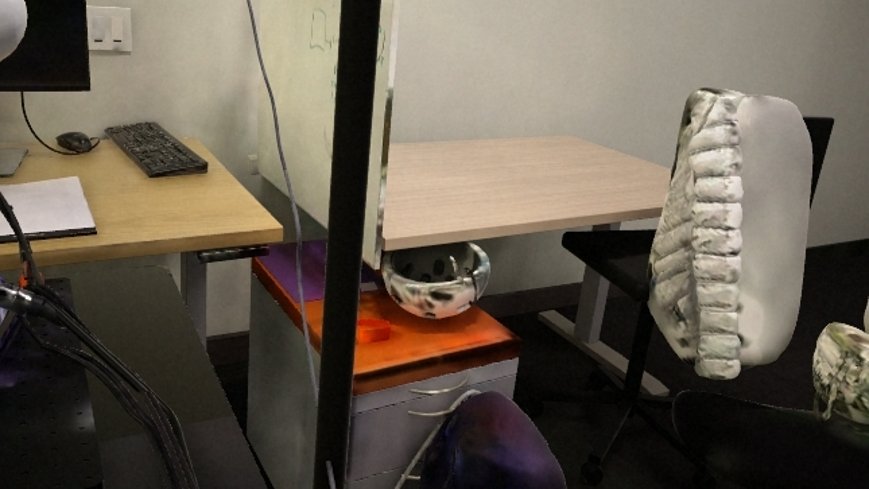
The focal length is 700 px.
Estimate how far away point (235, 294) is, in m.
2.210
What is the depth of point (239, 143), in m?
2.067
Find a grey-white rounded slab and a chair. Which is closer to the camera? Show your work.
Grey-white rounded slab: at (730, 298), depth ≈ 138.4 cm
Chair: at (624, 264), depth ≈ 178.3 cm
Compare the depths: 138.4 < 178.3
Answer: grey-white rounded slab
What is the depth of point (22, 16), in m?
0.741
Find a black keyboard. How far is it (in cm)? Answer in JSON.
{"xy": [147, 142], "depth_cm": 172.9}
